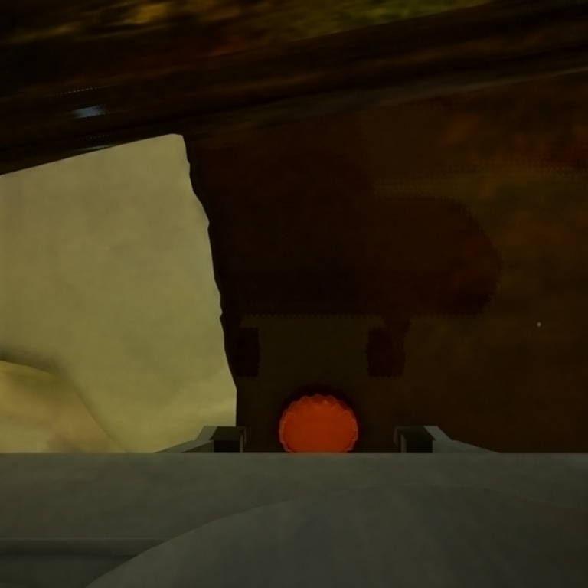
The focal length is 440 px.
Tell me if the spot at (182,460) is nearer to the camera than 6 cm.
no

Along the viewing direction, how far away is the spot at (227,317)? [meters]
0.163 m or so.

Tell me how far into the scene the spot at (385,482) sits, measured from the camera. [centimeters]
About 8.9 cm from the camera.

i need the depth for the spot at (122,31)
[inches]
I'd estimate 5.5 in.

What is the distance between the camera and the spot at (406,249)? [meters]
Somewhere near 0.152 m.

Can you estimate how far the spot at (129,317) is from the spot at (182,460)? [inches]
3.0 in

